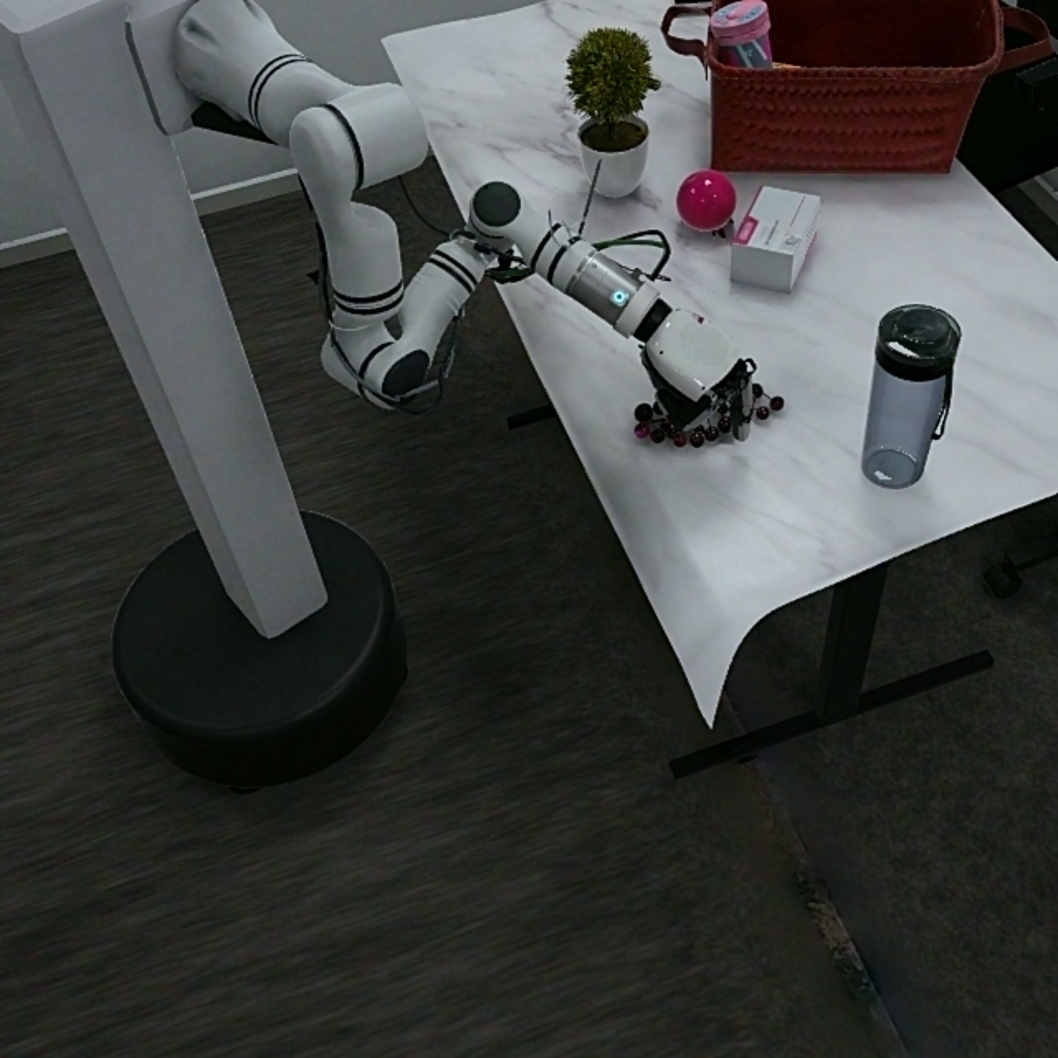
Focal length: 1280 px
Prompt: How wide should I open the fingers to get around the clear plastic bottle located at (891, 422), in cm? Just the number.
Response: 8

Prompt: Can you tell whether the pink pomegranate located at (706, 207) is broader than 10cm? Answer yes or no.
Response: No.

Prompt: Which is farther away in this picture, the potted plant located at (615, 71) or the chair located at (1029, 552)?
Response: chair

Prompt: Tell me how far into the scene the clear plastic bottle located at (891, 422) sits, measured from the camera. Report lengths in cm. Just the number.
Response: 132

